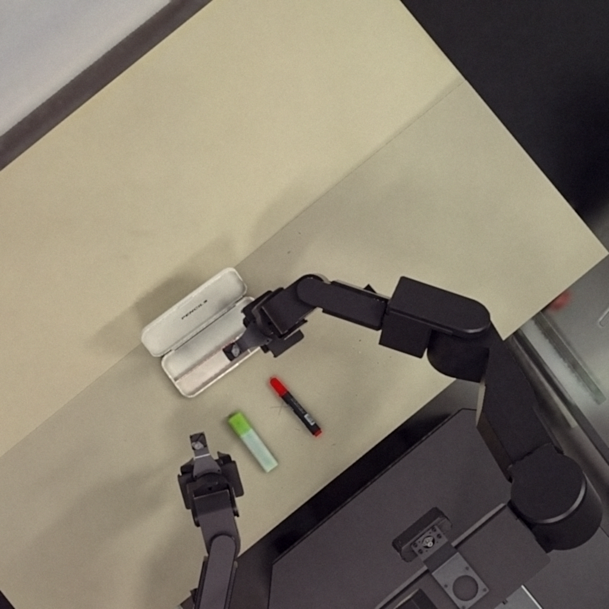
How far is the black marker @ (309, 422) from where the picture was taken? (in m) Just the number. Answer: 4.29
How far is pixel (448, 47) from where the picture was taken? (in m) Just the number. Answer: 5.14
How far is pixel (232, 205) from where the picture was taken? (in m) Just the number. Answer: 4.33
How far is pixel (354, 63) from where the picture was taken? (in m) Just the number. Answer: 4.35
